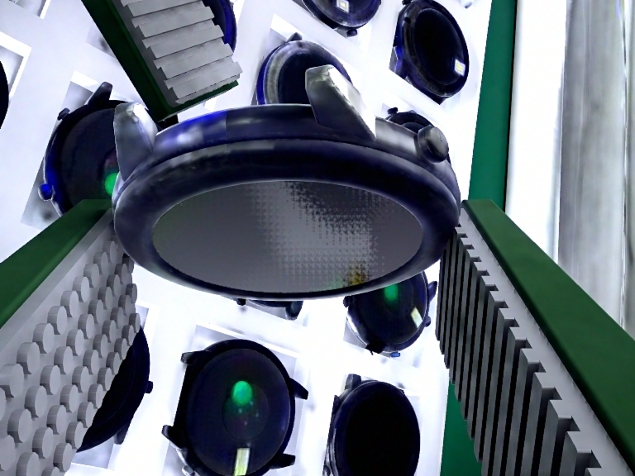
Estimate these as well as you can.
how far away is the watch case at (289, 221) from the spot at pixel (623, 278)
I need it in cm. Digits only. 40.0
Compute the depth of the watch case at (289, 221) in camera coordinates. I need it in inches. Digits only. 3.7
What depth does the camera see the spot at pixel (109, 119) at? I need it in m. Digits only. 0.223
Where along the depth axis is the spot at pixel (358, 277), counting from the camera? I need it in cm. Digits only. 11.3
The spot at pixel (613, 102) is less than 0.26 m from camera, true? no
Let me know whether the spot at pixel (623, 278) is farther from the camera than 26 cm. yes
